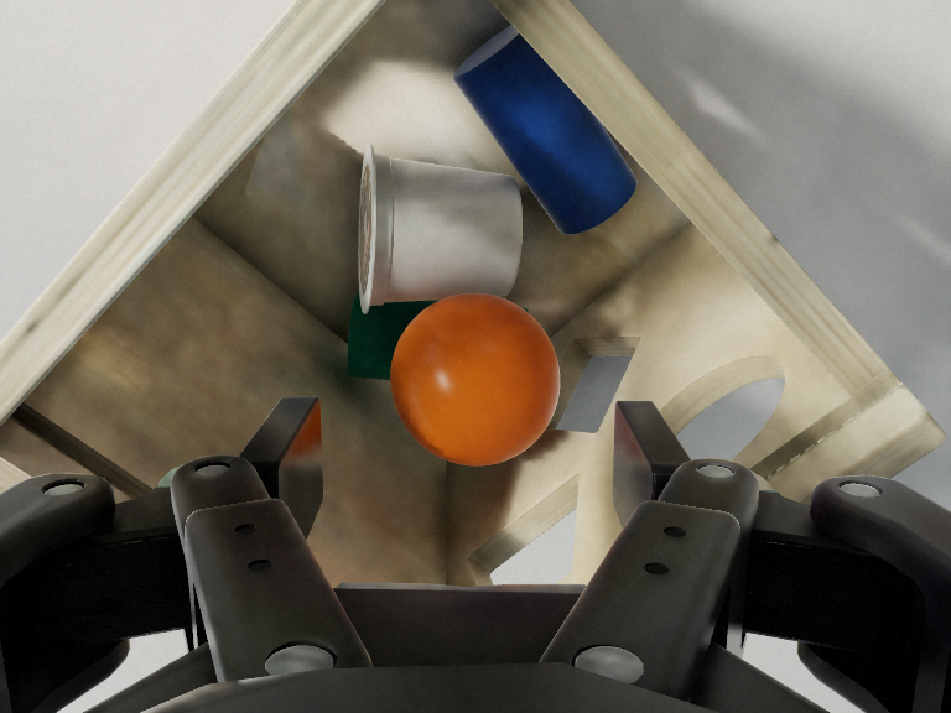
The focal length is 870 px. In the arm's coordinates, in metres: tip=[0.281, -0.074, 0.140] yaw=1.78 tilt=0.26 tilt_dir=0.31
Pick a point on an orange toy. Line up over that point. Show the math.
Orange toy: pixel (464, 358)
Spot straight below the gripper: (461, 269)
Error right in the picture ≈ 0.000 m
Error up in the picture ≈ -0.013 m
Picture right, in the arm's axes = (cos(yaw), sin(yaw)) = (cos(1.78), sin(1.78)) = (-0.208, 0.978)
Picture up, in the arm's axes = (-sin(yaw), cos(yaw)) = (-0.978, -0.208)
Move = error right * picture right + error up * picture up = 0.000 * (-0.208, 0.978) + (-0.013) * (-0.978, -0.208) = (0.013, 0.003) m
New position = tip + move = (0.281, -0.074) + (0.013, 0.003) = (0.294, -0.071) m
Distance to move = sqrt(0.013^2 + 0.003^2) = 0.013 m
Lined up to begin with (within 0.02 m)? 0.013 < 0.02, so yes
